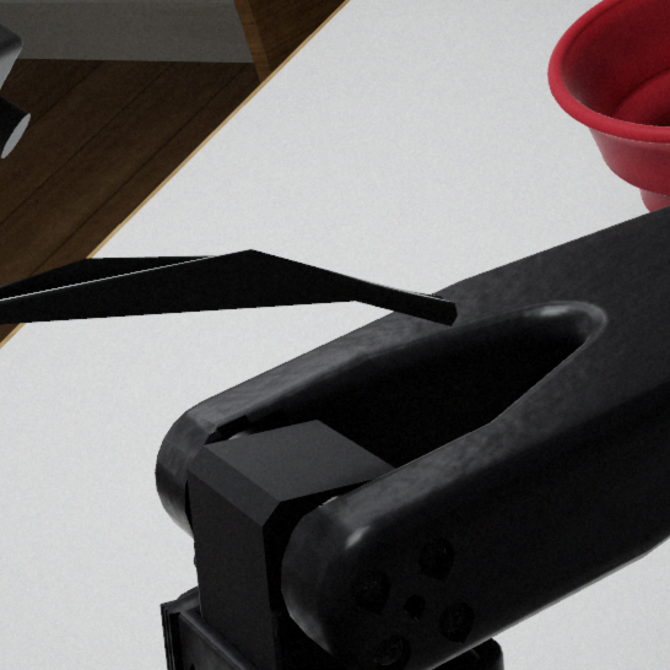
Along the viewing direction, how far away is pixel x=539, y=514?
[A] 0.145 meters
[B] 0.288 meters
B
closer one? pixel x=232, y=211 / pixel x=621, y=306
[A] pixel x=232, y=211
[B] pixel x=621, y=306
B
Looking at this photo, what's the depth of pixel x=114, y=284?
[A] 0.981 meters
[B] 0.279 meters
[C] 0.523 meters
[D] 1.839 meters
B
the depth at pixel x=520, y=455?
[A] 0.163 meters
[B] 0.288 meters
B
